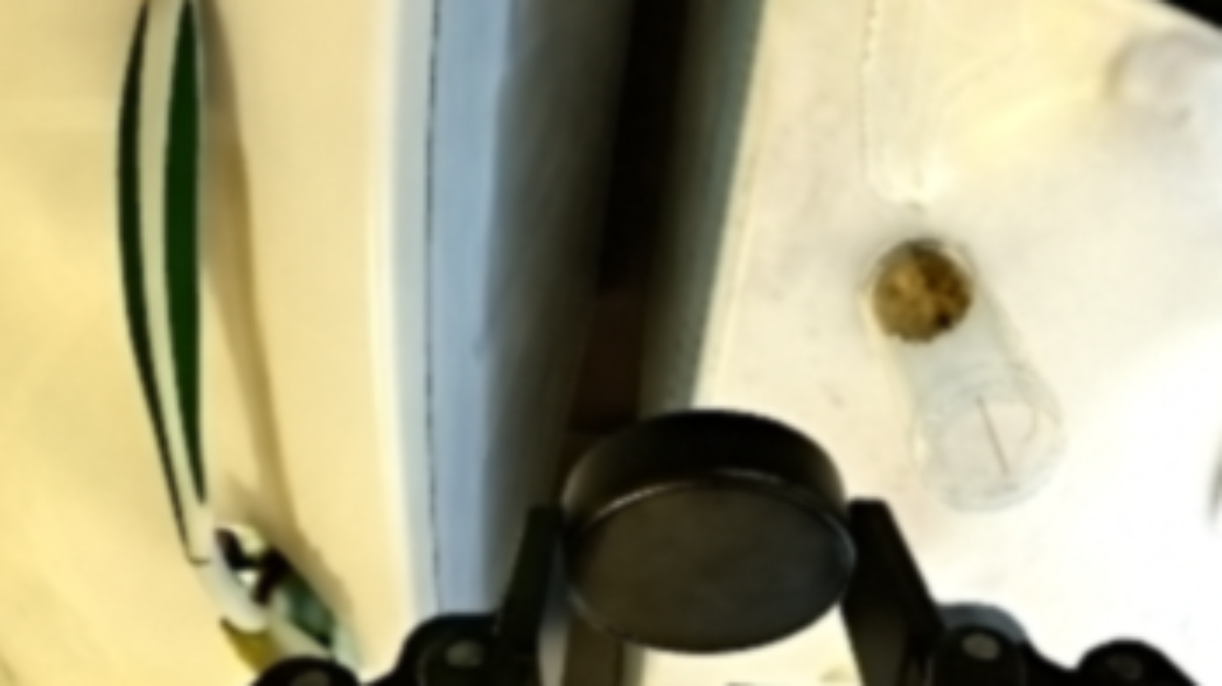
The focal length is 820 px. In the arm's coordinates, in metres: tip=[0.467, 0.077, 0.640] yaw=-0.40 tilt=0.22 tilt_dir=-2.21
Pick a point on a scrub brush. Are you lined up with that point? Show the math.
Scrub brush: at (166, 309)
Going straight down, the gripper lands at: (702, 14)
Gap right in the picture ~ -0.136 m
Gap up in the picture ~ 0.015 m, ignoring height (the point only appears below the landing spot because of the viewpoint)
Picture right, in the arm's axes = (cos(yaw), sin(yaw)) = (cos(-0.40), sin(-0.40)) = (0.921, -0.389)
Picture up, in the arm's axes = (-sin(yaw), cos(yaw)) = (0.389, 0.921)
Move = gap right * picture right + gap up * picture up = -0.136 * (0.921, -0.389) + 0.015 * (0.389, 0.921) = (-0.119, 0.067) m
Target = tip + move = (0.467, 0.077) + (-0.119, 0.067) = (0.348, 0.144) m
Length of the move = sqrt((-0.119)**2 + 0.067**2) = 0.137 m
Lined up (within 0.02 m)? 0.137 >= 0.02, so no
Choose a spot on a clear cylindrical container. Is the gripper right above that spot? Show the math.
Clear cylindrical container: at (943, 337)
Going straight down, the gripper lands at: (702, 14)
Gap right in the picture ~ 0.070 m
Gap up in the picture ~ -0.017 m
Picture right, in the arm's axes = (cos(yaw), sin(yaw)) = (cos(-0.40), sin(-0.40)) = (0.921, -0.389)
Picture up, in the arm's axes = (-sin(yaw), cos(yaw)) = (0.389, 0.921)
Move = gap right * picture right + gap up * picture up = 0.070 * (0.921, -0.389) + (-0.017) * (0.389, 0.921) = (0.058, -0.043) m
Target = tip + move = (0.467, 0.077) + (0.058, -0.043) = (0.525, 0.034) m
Length of the move = sqrt(0.058**2 + (-0.043)**2) = 0.072 m
Lined up (within 0.02 m)? 0.072 >= 0.02, so no
